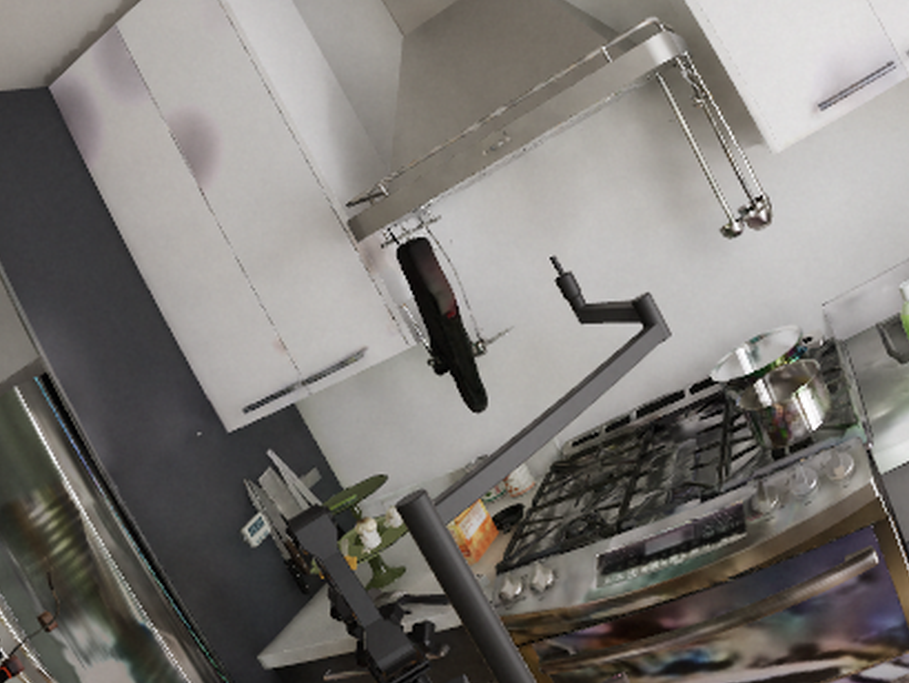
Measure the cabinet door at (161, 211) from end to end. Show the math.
Actual span ≈ 106.1 cm
Edges: (80, 57), (268, 414)
Span in the image = √((268 - 80)² + (414 - 57)²) = 403 px
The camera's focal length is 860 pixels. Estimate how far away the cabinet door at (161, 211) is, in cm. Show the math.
Distance = focal length × actual span / span in the image = 860 × 106.1 / 403 = 226.4 cm
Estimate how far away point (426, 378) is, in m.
2.284
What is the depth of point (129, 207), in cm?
222.6
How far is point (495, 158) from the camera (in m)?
1.601
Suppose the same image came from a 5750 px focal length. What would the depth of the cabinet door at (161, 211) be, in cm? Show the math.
Distance = focal length × actual span / span in the image = 5750 × 106.1 / 403 = 1513.8 cm
